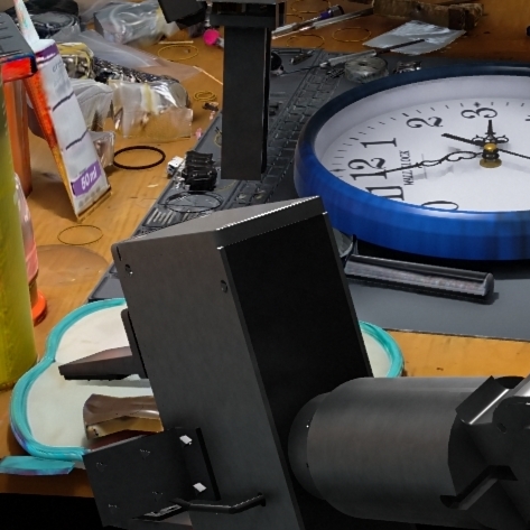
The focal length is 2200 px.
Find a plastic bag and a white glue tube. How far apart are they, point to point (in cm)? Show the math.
Plastic bag: at (146, 103), depth ≈ 151.2 cm
White glue tube: at (56, 92), depth ≈ 139.2 cm
Offset in the image plane ≈ 4.6 cm
Depth offset = 151.2 - 139.2 = 12.0 cm
Total distance = sqrt(offset in the image plane^2 + depth offset^2) = sqrt(4.6^2 + 12.0^2) = 12.9 cm
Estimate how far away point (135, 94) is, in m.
1.51
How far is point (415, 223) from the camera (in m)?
1.32
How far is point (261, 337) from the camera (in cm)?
73.1
